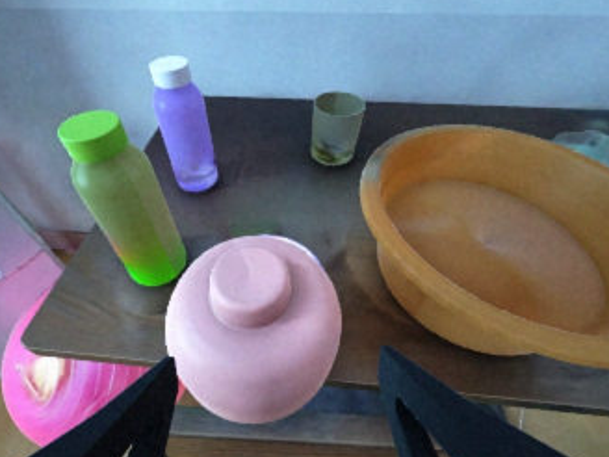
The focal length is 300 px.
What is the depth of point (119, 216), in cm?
28.5
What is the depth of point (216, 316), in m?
0.158
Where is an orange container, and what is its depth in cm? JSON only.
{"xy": [606, 296], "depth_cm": 30.7}
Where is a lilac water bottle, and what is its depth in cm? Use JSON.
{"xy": [175, 117], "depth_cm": 39.5}
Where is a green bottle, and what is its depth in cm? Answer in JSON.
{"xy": [162, 257], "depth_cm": 34.7}
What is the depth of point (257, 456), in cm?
30.4
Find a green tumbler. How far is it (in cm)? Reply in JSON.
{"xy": [333, 119], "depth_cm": 46.9}
